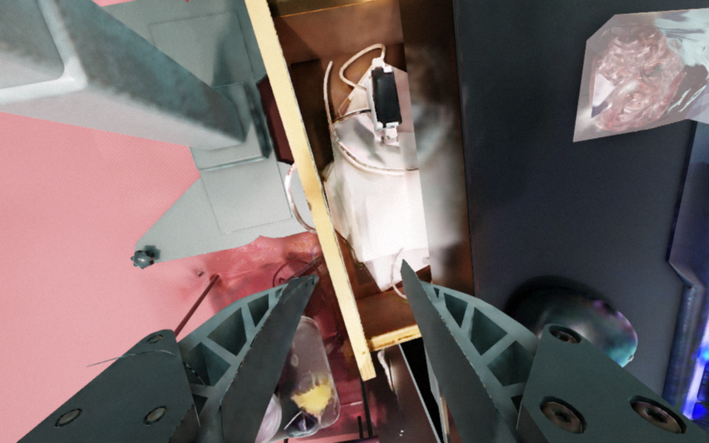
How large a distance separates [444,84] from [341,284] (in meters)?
0.182

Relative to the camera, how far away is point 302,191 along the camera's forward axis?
847 millimetres

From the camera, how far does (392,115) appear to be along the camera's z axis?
26.1cm

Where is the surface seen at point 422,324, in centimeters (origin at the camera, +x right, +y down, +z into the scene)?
(2.7, 4.1, 9.4)

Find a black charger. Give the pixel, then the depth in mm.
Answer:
(386, 90), 255 mm

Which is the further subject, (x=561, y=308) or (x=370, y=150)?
(x=370, y=150)

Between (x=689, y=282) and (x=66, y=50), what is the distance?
58.1 cm

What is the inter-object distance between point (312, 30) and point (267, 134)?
0.632m

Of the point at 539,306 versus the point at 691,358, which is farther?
the point at 691,358

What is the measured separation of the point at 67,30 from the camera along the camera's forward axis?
0.235 metres

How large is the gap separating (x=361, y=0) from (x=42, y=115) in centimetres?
39.0

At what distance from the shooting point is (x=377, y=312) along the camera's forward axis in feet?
1.012

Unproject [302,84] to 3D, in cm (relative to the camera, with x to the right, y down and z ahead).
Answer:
(-6.3, -16.5, 28.3)

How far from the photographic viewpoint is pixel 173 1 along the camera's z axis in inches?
27.29

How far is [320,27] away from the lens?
222mm

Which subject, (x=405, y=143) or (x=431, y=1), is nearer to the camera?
(x=431, y=1)

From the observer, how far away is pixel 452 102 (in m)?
0.148

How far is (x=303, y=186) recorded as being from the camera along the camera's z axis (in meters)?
0.206
